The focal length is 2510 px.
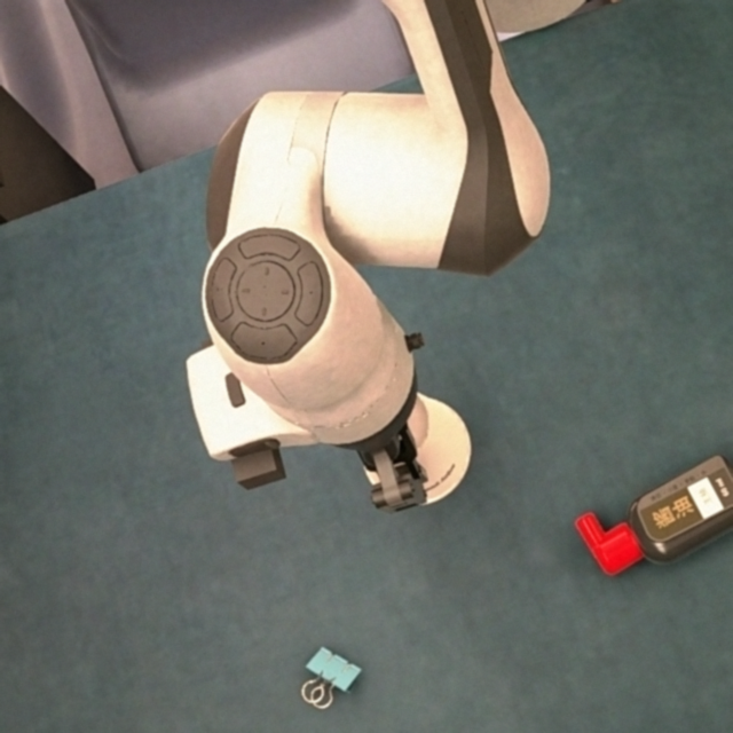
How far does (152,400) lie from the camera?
5.900ft

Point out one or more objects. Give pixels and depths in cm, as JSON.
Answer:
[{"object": "black bottle", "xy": [662, 518], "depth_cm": 166.4}, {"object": "blue binder clip", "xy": [345, 678], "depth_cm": 170.3}]

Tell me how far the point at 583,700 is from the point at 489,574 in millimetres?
108

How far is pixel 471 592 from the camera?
1711 mm

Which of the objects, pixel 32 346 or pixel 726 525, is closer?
pixel 726 525

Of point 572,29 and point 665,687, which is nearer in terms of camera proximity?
point 665,687

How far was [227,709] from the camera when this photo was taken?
5.668ft

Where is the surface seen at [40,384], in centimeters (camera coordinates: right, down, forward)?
(-23.7, 1.3, 182.1)

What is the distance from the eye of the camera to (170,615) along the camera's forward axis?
69.06 inches

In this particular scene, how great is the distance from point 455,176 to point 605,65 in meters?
0.48

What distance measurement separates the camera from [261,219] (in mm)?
1329

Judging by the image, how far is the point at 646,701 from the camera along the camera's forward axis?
1.67m

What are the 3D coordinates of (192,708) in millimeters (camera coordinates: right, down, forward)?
(-120, 236, 1733)

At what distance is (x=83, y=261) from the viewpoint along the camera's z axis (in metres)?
1.84

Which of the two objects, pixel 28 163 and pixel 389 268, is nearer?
pixel 389 268

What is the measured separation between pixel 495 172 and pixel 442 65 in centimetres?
7.1

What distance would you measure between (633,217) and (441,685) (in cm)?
35.3

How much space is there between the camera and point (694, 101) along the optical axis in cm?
176.6
